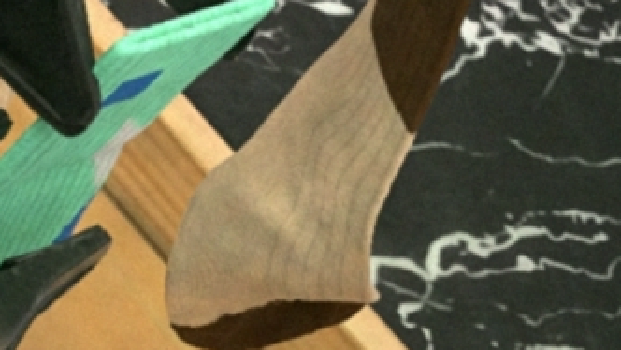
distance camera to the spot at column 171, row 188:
178 centimetres
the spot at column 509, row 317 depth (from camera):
185 centimetres
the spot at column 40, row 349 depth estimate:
174 centimetres
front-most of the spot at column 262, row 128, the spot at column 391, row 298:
the spot at column 262, row 128
